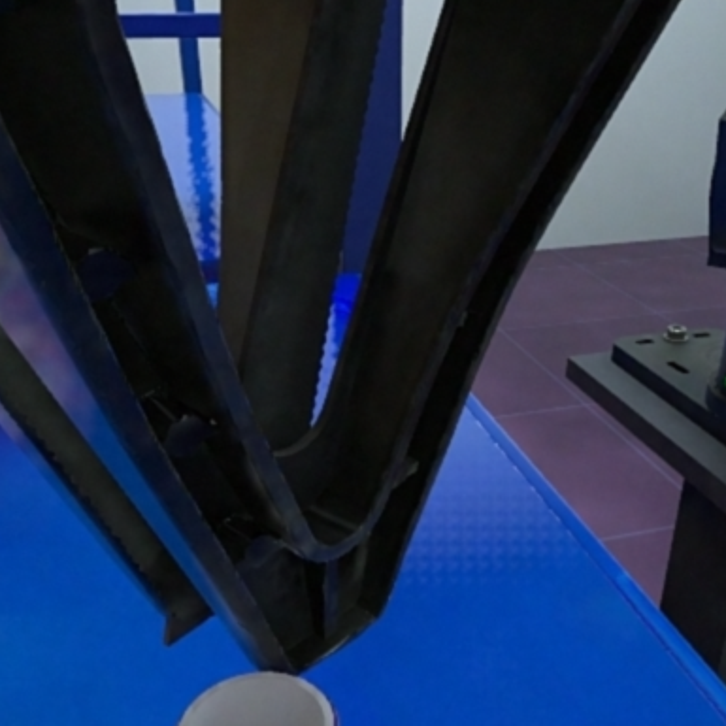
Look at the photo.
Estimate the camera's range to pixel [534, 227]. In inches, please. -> 2.7 inches or so.
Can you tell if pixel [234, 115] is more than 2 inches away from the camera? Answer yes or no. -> Yes
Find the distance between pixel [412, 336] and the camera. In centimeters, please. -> Pixel [412, 336] sits about 6.9 centimeters away.
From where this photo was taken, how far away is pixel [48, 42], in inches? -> I'd say 1.4 inches.
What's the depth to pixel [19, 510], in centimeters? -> It's about 35.7 centimeters away.
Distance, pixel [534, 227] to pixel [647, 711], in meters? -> 0.224 meters or so.
